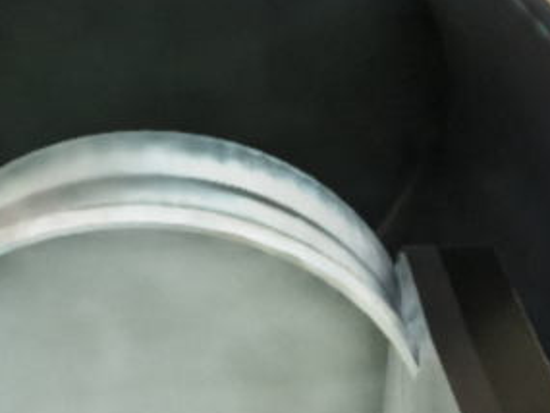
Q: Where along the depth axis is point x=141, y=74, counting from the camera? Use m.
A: Point x=141, y=74 sits about 0.153 m away.
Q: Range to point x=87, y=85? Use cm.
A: 15.3 cm.
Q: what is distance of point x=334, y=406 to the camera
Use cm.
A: About 11.7 cm from the camera.
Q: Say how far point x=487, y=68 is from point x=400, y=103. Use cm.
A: Looks like 1.7 cm.
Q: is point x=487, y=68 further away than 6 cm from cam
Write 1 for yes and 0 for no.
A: 1
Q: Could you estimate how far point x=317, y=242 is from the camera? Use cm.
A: Looks like 9.9 cm.
